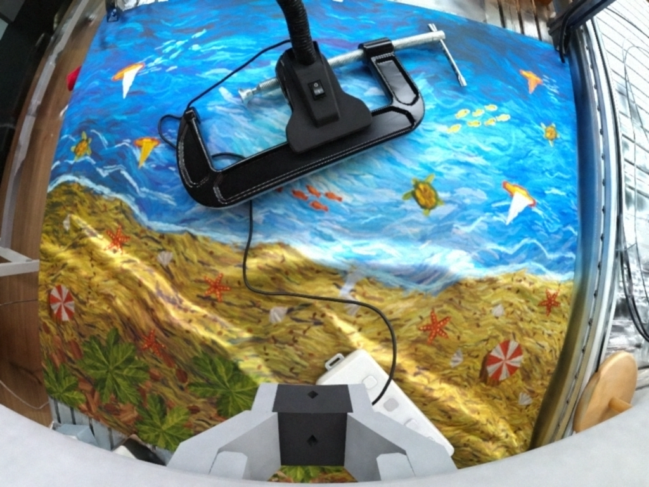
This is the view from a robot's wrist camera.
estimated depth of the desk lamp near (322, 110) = 30.6 cm
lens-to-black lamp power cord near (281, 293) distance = 34.5 cm
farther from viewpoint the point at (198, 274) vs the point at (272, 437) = the point at (198, 274)
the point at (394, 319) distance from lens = 36.2 cm
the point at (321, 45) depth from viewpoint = 36.1 cm
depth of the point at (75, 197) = 34.9 cm
